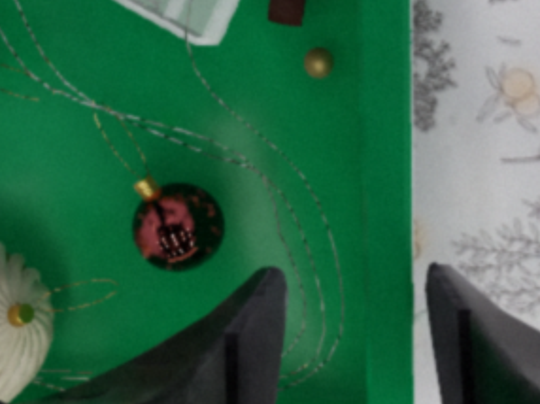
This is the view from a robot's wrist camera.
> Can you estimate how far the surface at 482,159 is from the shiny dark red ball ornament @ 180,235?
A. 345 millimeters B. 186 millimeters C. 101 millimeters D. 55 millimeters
C.
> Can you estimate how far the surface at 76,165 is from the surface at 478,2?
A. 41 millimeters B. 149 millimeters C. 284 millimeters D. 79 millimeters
B.
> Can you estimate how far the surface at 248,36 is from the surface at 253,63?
9 millimeters
